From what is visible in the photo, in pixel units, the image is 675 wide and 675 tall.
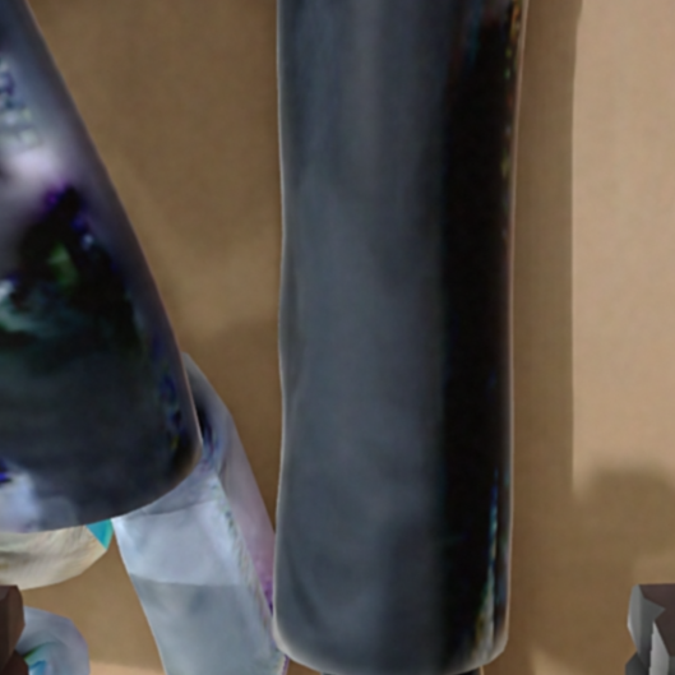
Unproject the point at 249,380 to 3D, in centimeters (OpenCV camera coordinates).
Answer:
(-2.1, 1.0, 31.7)

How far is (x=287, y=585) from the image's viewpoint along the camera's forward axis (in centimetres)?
26.6

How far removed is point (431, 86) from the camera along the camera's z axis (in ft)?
0.757

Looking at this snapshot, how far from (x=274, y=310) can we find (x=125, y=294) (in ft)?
0.236

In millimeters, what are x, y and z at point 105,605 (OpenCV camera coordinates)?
(-61, 71, 357)

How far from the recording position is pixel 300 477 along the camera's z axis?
260 mm

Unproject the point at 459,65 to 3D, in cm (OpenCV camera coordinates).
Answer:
(2.1, -4.7, 23.2)

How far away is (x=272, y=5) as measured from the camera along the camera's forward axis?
0.951 ft

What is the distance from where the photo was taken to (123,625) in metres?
0.355

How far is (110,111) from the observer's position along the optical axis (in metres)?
0.317

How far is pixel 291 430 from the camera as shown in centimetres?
26.5

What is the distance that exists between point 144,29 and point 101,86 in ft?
0.061

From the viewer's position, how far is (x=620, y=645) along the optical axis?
28.8 centimetres

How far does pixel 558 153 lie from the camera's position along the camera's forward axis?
268mm

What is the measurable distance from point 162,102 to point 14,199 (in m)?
0.093
